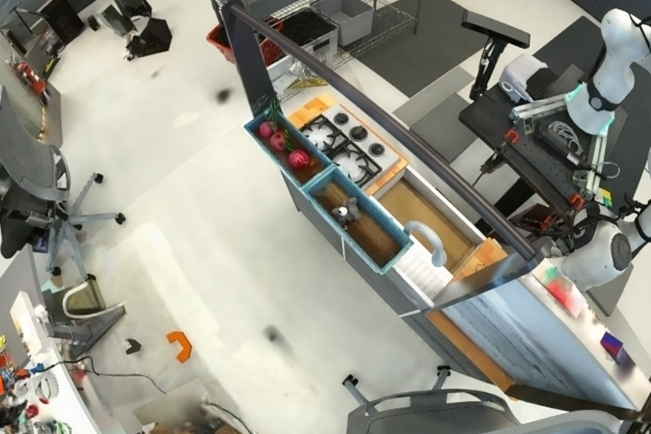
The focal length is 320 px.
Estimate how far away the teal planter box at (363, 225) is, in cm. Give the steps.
Real span ≈ 26.4 cm
Edges: (315, 177), (397, 260)
Span in the image = √((397 - 315)² + (260 - 177)²) = 117 px
Distance = focal length · real span / span in the image = 320 · 26.4 / 117 = 72.2 cm
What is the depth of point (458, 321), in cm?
71.7
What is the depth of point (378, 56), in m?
1.919
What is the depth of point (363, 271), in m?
1.173
